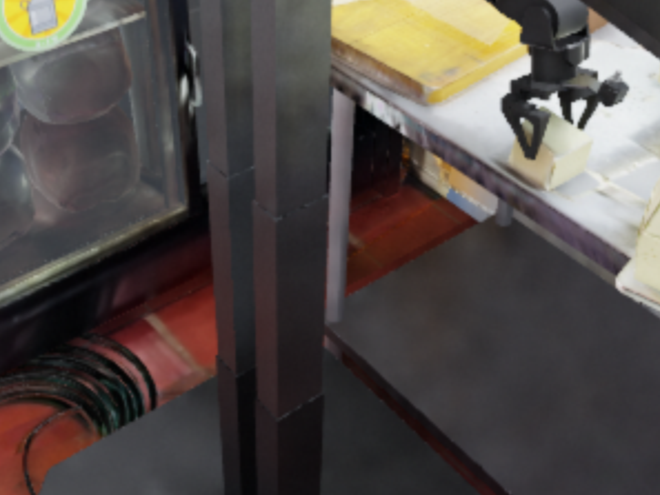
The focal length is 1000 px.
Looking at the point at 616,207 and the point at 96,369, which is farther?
the point at 96,369

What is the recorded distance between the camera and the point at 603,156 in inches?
54.57

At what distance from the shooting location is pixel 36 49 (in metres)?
1.709

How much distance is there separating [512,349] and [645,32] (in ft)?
3.936

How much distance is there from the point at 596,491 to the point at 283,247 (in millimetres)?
935

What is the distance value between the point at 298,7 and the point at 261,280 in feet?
1.215

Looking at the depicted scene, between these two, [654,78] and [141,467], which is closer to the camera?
[654,78]

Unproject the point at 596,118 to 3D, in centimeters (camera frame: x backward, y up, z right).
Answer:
(-145.4, 18.6, 38.1)

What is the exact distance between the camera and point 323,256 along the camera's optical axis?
120.2 centimetres

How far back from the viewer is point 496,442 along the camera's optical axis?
186.8cm

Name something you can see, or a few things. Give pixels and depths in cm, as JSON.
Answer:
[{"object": "pale yellow cheese block", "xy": [574, 149], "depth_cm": 130.7}, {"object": "glass fridge door", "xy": [76, 98], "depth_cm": 182.3}]

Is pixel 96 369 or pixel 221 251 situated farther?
pixel 96 369

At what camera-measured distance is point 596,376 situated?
1.994 metres

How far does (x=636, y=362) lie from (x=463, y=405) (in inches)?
14.54

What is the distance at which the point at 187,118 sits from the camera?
2.026 meters

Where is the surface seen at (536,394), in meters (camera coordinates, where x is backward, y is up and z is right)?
(-1.956, -0.278, 0.392)

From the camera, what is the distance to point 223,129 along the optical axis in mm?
1122

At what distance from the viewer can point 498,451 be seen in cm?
185.3
